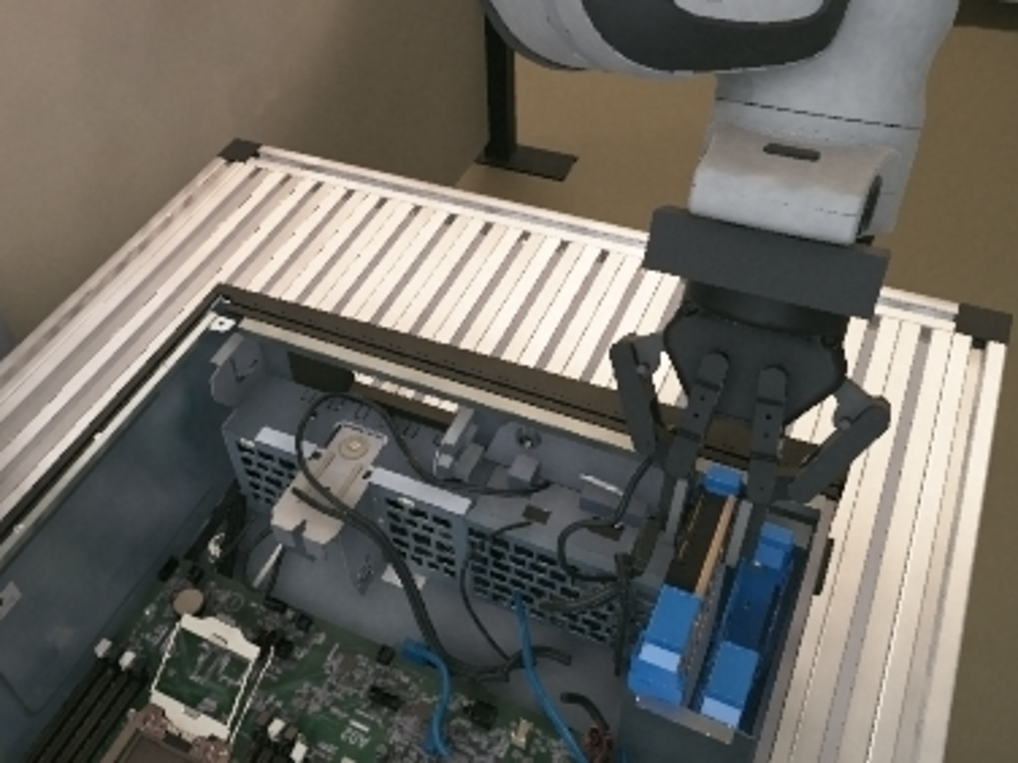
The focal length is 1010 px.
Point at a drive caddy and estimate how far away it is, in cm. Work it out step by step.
Pixel: (694, 599)
Edges: (654, 697), (739, 473)
Span in the image = √((739 − 654)² + (697 − 473)²) = 240 px
Physical span ≈ 11.7 cm
Depth = focal length × physical span / span in the image = 1010 × 11.7 / 240 = 49.2 cm
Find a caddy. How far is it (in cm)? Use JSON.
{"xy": [756, 591], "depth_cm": 56.5}
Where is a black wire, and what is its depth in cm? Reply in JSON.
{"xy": [542, 604], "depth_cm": 47.3}
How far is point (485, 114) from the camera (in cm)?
239.0
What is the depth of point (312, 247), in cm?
100.9
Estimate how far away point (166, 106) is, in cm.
136.4
